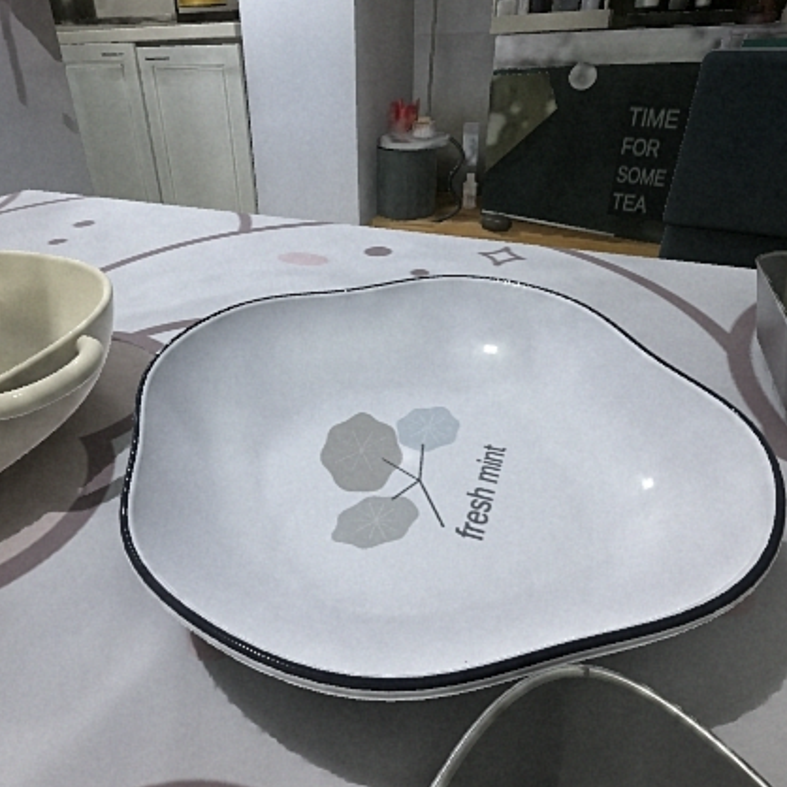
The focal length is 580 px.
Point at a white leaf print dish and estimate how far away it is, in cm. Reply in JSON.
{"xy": [499, 422], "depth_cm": 23.4}
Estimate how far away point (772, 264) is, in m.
0.278
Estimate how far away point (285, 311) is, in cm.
26.7
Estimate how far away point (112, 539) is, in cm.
19.3
